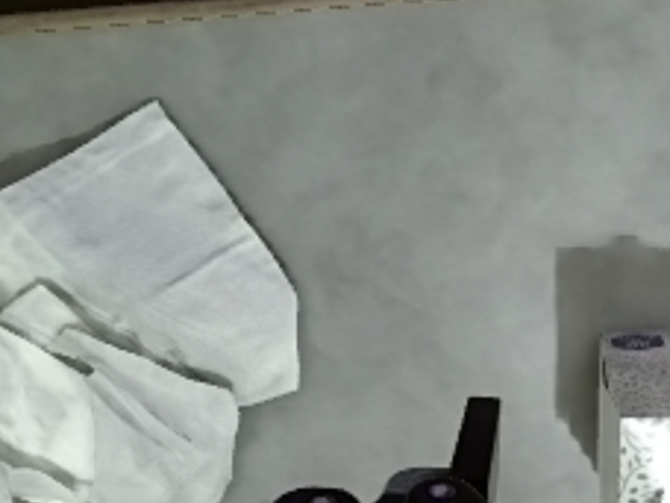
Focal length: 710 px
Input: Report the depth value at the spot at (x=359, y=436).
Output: 517 millimetres
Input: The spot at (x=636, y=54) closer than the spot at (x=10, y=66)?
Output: yes
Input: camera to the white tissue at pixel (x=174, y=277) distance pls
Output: 499 millimetres
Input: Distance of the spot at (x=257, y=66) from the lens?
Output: 477 millimetres
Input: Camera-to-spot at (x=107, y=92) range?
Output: 510 millimetres
